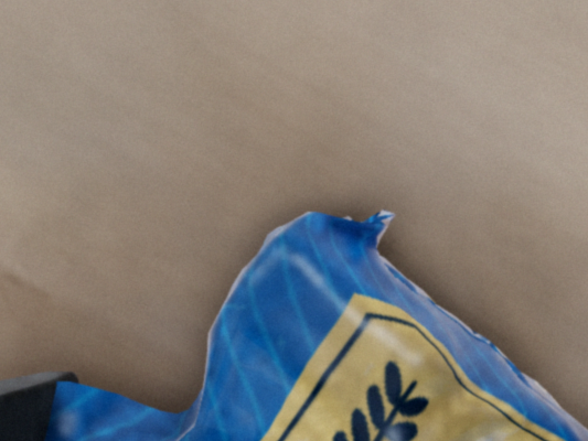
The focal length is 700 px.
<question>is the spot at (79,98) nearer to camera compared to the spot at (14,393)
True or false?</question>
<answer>False</answer>
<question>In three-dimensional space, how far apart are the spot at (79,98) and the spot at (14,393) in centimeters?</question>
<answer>Approximately 5.3 cm</answer>
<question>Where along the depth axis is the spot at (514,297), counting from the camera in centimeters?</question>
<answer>Approximately 12.0 cm</answer>
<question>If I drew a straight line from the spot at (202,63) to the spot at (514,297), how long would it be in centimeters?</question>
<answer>Approximately 6.6 cm</answer>
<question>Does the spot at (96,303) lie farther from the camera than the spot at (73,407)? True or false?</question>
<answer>True</answer>
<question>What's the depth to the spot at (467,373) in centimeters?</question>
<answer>Approximately 9.2 cm</answer>
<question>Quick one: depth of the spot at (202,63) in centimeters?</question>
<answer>Approximately 11.6 cm</answer>
